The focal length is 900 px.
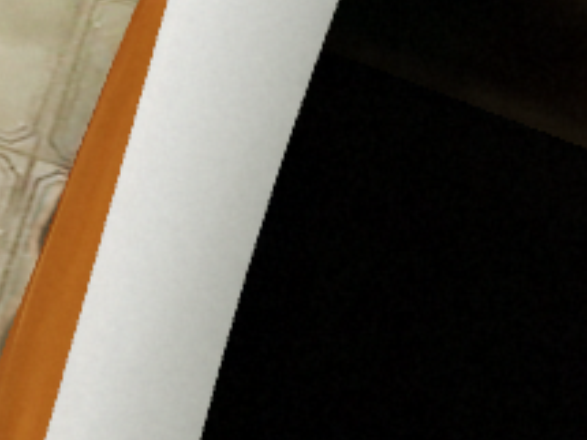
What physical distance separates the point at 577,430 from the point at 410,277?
0.019 m

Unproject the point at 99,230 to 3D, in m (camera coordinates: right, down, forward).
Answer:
(-0.122, 0.008, 0.560)

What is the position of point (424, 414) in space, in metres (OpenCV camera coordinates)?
(0.011, 0.017, 0.087)

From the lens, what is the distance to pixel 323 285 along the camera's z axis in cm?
9.1

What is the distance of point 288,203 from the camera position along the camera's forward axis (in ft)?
0.311

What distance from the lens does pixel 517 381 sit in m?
0.093

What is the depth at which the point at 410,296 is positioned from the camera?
0.309 feet

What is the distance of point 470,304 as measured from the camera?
9.6 cm

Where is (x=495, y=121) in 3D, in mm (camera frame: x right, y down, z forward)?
(23, -12, 113)

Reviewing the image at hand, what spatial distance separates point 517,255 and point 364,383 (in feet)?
0.084

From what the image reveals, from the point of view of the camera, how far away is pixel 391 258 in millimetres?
96

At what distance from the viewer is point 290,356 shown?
85 millimetres

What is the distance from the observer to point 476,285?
0.098 metres

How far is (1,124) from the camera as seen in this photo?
0.980m
